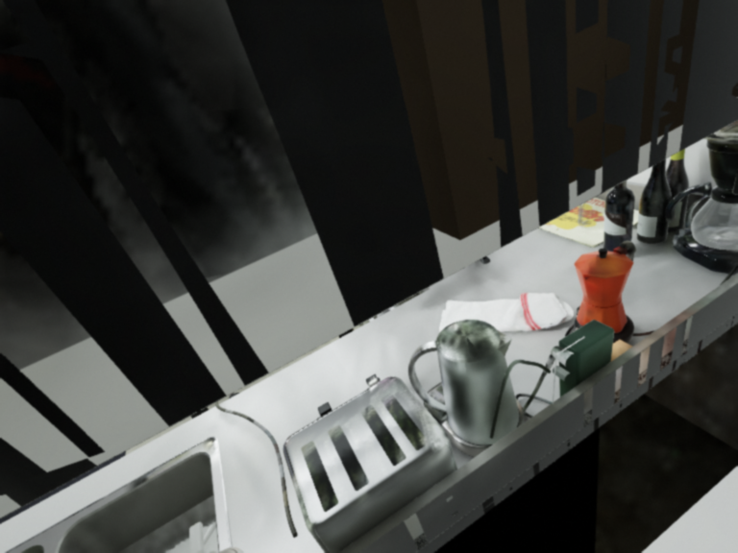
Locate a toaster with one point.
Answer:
(358,486)

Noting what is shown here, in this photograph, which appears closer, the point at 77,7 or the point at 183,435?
the point at 77,7

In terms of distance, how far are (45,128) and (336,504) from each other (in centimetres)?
67.4

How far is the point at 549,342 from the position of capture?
0.979m

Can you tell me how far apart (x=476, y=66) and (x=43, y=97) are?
0.536m

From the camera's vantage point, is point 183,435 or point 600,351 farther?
point 183,435

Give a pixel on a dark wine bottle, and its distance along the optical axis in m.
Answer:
(650, 201), 1.131 m

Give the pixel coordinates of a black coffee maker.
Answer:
[728,257]

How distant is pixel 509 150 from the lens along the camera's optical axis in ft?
1.427

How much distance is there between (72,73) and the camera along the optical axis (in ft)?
0.838

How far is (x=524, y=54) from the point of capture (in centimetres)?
43.5

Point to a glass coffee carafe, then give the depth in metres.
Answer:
(714, 233), 1.002 metres

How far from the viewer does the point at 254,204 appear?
640 mm

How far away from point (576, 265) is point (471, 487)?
0.529 meters

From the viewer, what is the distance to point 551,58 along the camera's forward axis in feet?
1.356

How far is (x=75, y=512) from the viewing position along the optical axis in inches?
37.55

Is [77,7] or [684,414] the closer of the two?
[77,7]

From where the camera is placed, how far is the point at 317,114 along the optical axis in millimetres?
332

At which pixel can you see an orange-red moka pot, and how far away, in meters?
(603, 289), 0.825 meters

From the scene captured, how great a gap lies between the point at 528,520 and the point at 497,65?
0.964 meters

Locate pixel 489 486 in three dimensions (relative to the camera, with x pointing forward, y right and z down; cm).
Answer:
(69.4, 22.1, 38.5)

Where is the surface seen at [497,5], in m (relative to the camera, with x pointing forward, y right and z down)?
(0.365, 0.124, -0.262)
